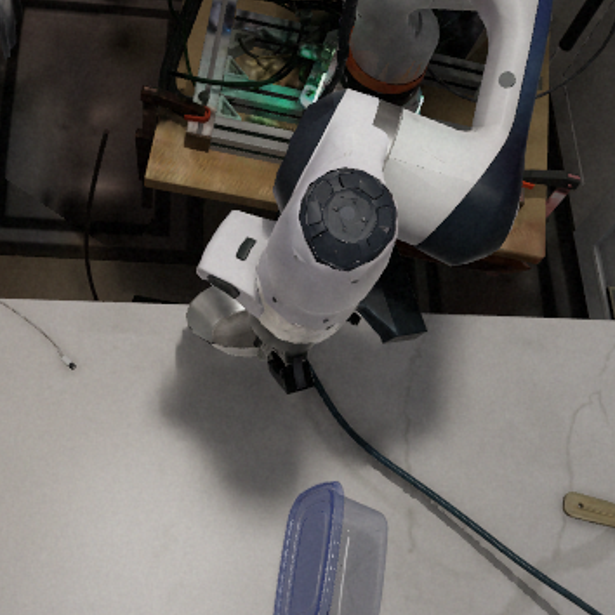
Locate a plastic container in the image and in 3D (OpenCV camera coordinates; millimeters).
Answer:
[308, 581], at (1, 268, 1002)

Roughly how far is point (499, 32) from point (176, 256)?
1.484 metres

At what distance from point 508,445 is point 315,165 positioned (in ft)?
1.843

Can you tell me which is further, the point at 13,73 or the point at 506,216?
the point at 13,73

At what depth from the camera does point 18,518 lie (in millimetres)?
1034

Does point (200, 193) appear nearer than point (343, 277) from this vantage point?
No

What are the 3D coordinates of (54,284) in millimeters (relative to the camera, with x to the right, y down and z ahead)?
(-537, -50, 2128)

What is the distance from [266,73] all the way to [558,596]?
0.875 metres

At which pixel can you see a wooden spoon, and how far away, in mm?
[603, 515], 1152 mm

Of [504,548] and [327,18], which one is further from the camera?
[327,18]

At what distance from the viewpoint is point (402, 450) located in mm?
1145

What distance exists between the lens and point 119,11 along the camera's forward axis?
2448mm

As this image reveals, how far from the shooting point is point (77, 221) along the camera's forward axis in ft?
7.193

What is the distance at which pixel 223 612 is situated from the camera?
3.401ft

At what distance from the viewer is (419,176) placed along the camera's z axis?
29.56 inches

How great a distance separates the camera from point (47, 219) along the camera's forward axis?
2180 millimetres

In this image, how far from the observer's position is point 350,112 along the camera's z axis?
29.65 inches

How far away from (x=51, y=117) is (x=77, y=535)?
1461 mm

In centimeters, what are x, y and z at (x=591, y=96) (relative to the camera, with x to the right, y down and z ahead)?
(62.5, -46.5, 223.3)
